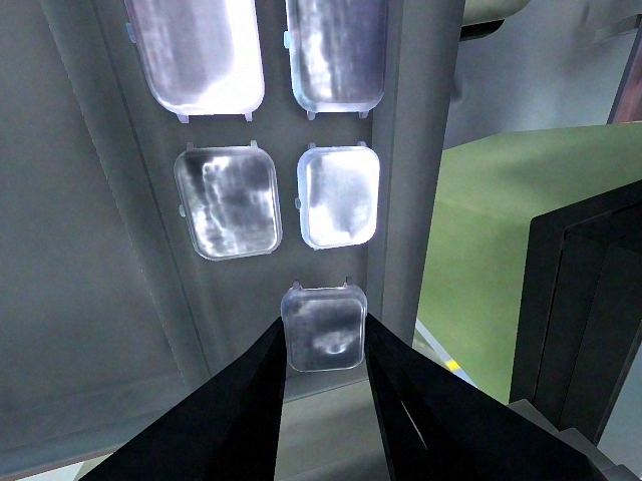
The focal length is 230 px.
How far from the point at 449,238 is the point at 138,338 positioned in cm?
40.2

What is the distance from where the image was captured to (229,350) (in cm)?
13.1

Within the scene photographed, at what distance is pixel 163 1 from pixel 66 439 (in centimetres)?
17.6

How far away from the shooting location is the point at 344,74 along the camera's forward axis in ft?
0.283

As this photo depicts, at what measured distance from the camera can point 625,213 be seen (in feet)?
0.616

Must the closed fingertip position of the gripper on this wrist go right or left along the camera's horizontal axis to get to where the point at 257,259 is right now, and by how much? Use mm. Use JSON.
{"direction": "left", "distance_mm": 33}

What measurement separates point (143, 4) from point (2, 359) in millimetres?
154

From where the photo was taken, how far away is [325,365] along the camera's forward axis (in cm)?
10.9

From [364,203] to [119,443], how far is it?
166 mm

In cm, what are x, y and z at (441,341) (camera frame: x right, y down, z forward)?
(27.2, 22.7, 52.7)

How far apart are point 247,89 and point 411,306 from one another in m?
0.126

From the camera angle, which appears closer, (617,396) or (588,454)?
(588,454)

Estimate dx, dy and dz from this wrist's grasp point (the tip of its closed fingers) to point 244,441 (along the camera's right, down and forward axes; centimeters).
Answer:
(-2.7, 2.7, -3.2)

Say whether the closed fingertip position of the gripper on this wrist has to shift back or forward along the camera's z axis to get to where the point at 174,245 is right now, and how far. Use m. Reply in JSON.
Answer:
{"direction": "back", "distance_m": 0.021}

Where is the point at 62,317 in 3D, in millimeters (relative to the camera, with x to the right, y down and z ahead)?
(-114, 34, 103)

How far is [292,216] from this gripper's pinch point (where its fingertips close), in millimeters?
54

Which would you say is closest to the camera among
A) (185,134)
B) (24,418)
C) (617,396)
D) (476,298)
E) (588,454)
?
(185,134)

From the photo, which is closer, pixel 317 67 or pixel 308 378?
pixel 317 67

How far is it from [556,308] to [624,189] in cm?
12.3

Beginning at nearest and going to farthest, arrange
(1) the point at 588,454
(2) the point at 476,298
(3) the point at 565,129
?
(1) the point at 588,454, (2) the point at 476,298, (3) the point at 565,129

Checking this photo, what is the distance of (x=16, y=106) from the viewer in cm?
7.7

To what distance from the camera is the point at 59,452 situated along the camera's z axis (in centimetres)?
10.7

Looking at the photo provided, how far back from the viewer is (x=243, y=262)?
4.53 inches

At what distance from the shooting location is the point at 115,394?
12.0 cm

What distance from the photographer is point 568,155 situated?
1.272ft

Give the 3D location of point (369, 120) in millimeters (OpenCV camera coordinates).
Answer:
(22, -55, 106)

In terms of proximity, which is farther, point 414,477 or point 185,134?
point 185,134
